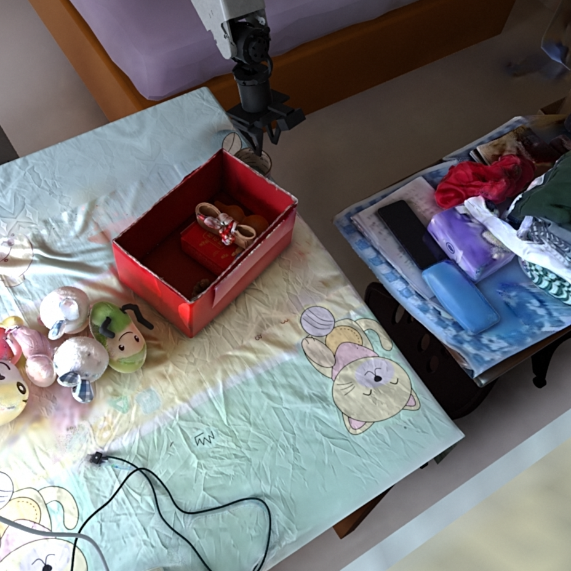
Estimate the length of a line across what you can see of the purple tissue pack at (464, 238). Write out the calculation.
Real size ≈ 14.9 cm
Edge pixels: (439, 212), (496, 270)
Size in pixels = √((496 − 439)² + (270 − 212)²) = 81 px
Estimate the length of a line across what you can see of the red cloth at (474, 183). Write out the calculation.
Real size ≈ 19.2 cm
Edge pixels: (436, 189), (533, 174)
Size in pixels = √((533 − 436)² + (189 − 174)²) = 98 px
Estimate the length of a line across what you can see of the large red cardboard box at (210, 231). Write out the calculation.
Real size ≈ 30.5 cm
Edge pixels: (143, 299), (265, 177)
Size in pixels = √((265 − 143)² + (299 − 177)²) = 173 px
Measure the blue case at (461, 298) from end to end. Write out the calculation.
Real size ≈ 14.6 cm
Edge pixels: (434, 265), (485, 329)
Size in pixels = √((485 − 434)² + (329 − 265)²) = 82 px
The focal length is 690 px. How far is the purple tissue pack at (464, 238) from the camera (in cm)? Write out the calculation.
Distance = focal length × real size ÷ size in pixels = 690 × 14.9 ÷ 81 = 126.9 cm
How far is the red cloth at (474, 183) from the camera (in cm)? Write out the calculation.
Distance = focal length × real size ÷ size in pixels = 690 × 19.2 ÷ 98 = 135.2 cm
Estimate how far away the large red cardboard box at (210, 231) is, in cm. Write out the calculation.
Distance = focal length × real size ÷ size in pixels = 690 × 30.5 ÷ 173 = 121.6 cm
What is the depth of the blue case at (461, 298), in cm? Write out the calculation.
Distance = focal length × real size ÷ size in pixels = 690 × 14.6 ÷ 82 = 122.9 cm
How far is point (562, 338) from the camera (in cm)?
179.6
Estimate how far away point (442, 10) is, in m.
2.46
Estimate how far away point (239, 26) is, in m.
1.18
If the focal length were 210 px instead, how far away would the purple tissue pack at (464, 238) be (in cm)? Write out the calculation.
Distance = focal length × real size ÷ size in pixels = 210 × 14.9 ÷ 81 = 38.6 cm
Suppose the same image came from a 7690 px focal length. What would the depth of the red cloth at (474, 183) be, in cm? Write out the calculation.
Distance = focal length × real size ÷ size in pixels = 7690 × 19.2 ÷ 98 = 1506.6 cm
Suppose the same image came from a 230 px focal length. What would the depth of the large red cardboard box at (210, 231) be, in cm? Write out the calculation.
Distance = focal length × real size ÷ size in pixels = 230 × 30.5 ÷ 173 = 40.5 cm
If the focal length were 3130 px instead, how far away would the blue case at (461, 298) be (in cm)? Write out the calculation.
Distance = focal length × real size ÷ size in pixels = 3130 × 14.6 ÷ 82 = 557.3 cm
